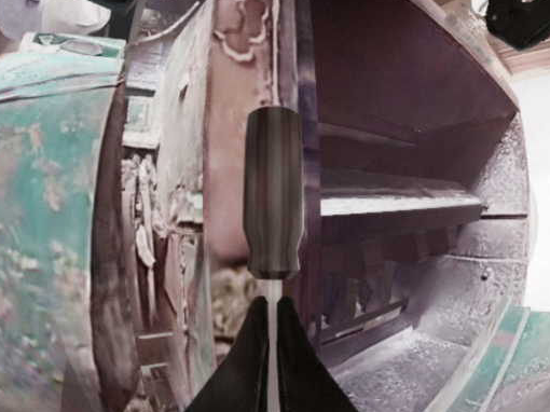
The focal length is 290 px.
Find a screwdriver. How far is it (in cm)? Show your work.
Location: (274, 216)
Endpoints: (247, 266), (299, 266)
Size in pixels = 299 - 247 = 52 px
True size ≈ 1.7 cm
Depth = focal length × true size / size in pixels = 290 × 1.7 / 52 = 9.5 cm
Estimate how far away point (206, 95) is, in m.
0.121
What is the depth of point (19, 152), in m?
0.136
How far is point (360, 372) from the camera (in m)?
0.530
